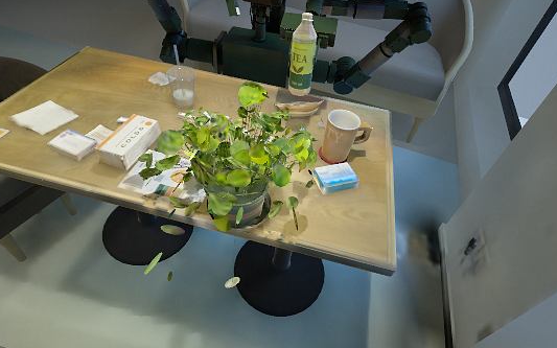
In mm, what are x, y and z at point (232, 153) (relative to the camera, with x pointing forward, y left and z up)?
(609, 86, 39)

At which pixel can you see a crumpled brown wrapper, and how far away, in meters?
(301, 108), 1.041 meters

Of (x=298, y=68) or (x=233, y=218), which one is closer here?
(x=233, y=218)

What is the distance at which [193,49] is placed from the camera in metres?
1.342

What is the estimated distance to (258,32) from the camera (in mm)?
1271

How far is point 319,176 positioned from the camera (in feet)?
2.802

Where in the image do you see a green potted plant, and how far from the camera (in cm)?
(231, 195), 61.0 cm

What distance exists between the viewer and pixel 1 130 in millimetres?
892

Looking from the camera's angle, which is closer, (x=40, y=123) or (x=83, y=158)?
(x=83, y=158)

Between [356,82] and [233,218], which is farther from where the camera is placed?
[356,82]

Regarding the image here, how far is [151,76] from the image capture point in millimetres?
1142

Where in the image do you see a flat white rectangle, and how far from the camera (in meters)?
[59, 116], 0.949 meters

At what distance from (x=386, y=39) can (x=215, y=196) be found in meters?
0.879

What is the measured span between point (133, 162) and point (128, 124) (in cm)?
11.0

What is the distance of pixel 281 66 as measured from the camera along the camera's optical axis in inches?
50.86

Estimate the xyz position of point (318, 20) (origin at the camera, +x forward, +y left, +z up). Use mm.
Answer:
(892, -111, 429)

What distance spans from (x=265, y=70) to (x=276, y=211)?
0.811m

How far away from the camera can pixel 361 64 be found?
1196mm

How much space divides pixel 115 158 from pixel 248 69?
704 mm

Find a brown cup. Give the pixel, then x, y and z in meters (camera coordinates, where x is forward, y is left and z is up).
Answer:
(335,144), at (0.876, -0.156, 0.080)

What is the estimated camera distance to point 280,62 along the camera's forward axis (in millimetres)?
1280
